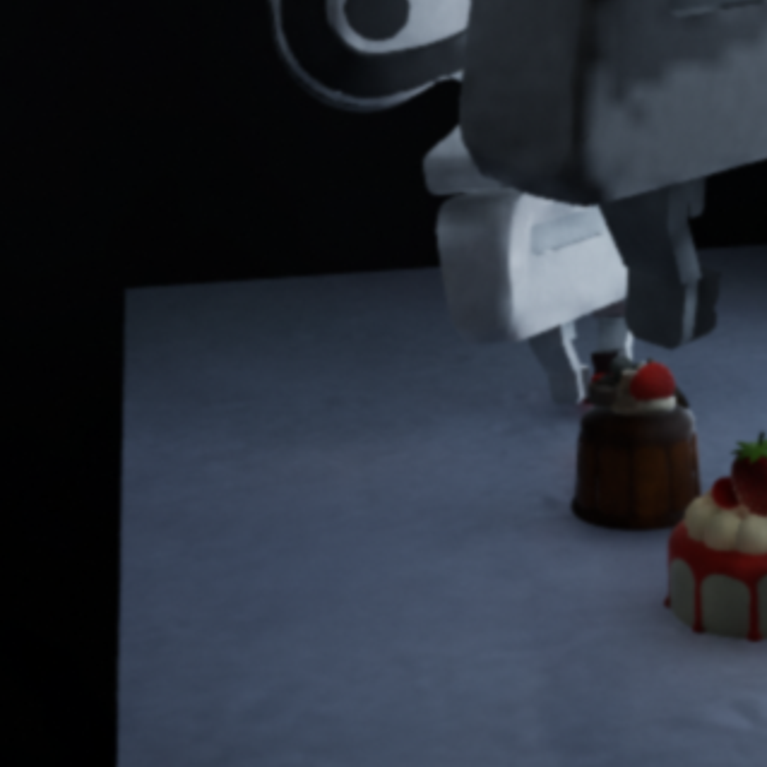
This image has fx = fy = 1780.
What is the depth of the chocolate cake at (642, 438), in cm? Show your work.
True span ≈ 7.6 cm
Opposite edges: (632, 531), (651, 358)
Span in the image = √((651 - 632)² + (531 - 358)²) = 174 px
Depth = focal length · true span / span in the image = 1780 · 7.6 / 174 = 77.7 cm
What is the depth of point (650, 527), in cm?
77.4
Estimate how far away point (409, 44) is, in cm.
88.8
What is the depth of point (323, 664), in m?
0.64
